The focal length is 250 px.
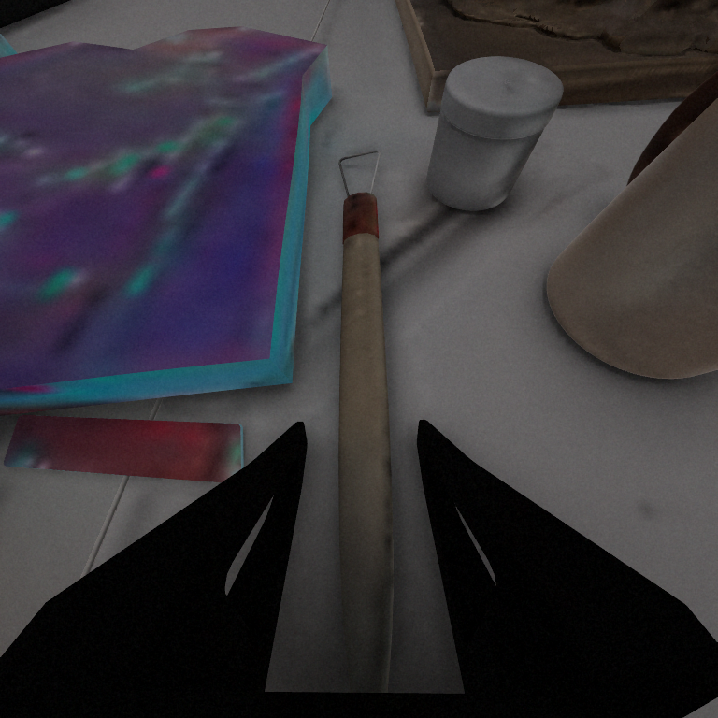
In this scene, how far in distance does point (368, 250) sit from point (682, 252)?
12.3cm

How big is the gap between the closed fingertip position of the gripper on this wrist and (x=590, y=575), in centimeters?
7.9

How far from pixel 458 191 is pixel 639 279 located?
0.11m

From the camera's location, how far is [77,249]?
0.13m

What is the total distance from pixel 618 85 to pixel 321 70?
9.72 inches

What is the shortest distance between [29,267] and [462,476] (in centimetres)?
20.8

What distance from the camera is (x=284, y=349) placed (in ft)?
0.40

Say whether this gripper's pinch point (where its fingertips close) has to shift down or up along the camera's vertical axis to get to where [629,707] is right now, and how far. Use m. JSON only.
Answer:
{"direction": "down", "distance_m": 0.021}

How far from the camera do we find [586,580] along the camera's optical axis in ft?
0.13

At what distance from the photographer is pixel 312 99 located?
210 millimetres

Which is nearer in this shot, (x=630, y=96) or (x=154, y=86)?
(x=154, y=86)

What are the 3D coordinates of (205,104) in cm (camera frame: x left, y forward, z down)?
(10.8, 17.7, -17.9)

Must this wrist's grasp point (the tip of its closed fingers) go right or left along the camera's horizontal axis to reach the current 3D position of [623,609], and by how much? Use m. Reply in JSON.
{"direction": "right", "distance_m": 0.035}

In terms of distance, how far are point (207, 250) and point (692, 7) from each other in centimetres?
40.4

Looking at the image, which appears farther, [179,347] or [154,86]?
[154,86]

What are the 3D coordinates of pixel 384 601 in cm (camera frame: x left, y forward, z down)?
(-0.9, 8.7, 8.4)

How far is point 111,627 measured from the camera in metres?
0.03

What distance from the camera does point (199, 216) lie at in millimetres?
133

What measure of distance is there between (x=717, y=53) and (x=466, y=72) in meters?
0.25

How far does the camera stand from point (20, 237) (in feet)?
0.43

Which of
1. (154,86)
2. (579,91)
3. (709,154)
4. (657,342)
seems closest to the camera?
(709,154)

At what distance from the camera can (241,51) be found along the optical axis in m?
0.20

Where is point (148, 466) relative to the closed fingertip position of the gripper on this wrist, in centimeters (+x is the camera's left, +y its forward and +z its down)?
(9.7, 0.5, 1.7)

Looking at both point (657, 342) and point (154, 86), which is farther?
point (154, 86)

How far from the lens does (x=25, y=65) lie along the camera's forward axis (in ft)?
0.67

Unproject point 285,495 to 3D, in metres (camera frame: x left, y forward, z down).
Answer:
(0.027, 0.092, 0.049)

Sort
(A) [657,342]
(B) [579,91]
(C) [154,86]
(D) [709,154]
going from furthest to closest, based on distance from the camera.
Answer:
(B) [579,91]
(C) [154,86]
(A) [657,342]
(D) [709,154]
